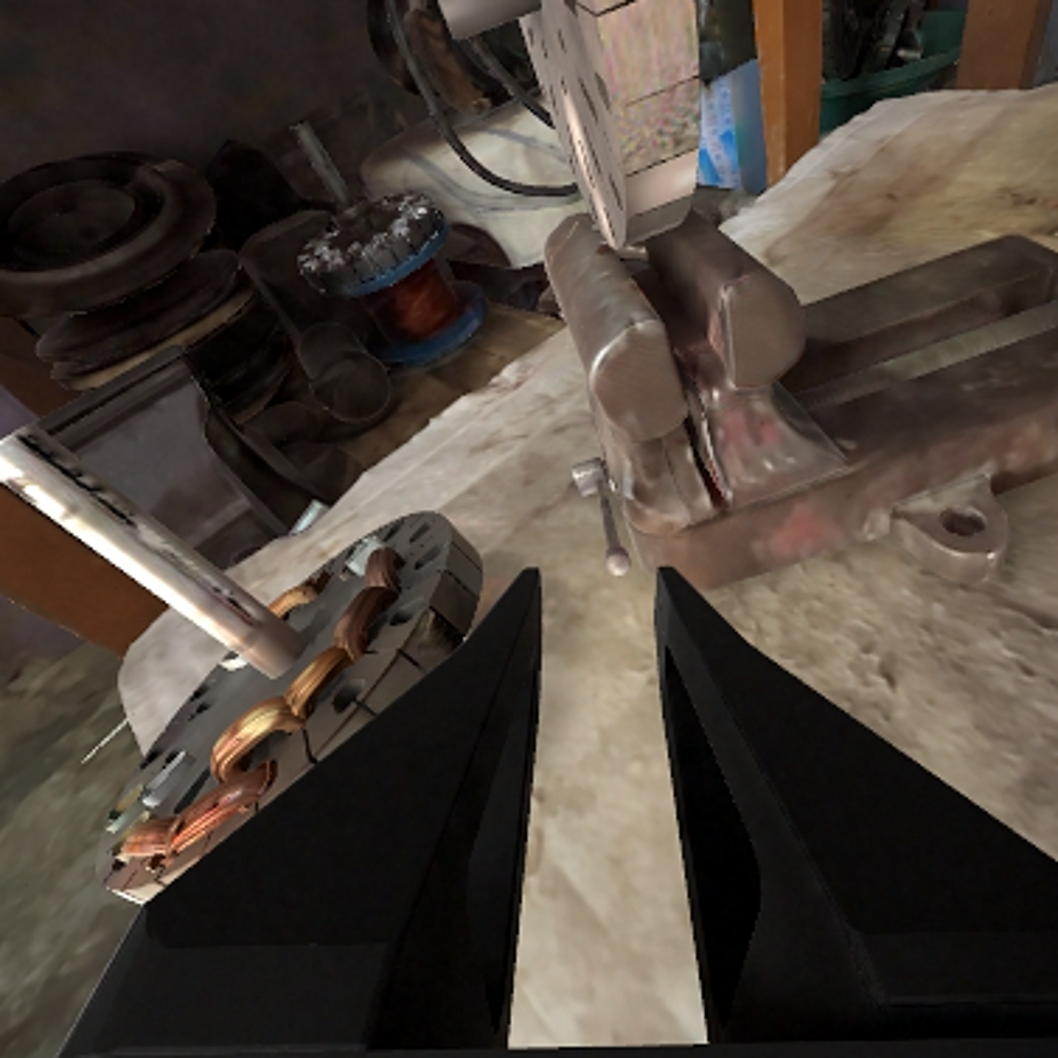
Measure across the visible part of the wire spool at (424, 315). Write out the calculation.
Real span ~ 9.9 cm
Edges: (392, 269), (449, 350)
Span in pixels = sqrt((449 - 392)**2 + (350 - 269)**2) = 99 px
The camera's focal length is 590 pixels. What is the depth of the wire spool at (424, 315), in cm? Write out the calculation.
Depth = focal length * real span / span in pixels = 590 * 9.9 / 99 = 59.0 cm
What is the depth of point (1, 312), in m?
0.509
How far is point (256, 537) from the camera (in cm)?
39.7
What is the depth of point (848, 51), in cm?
86.2
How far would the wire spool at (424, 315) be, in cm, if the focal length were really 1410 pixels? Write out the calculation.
Depth = focal length * real span / span in pixels = 1410 * 9.9 / 99 = 141.0 cm
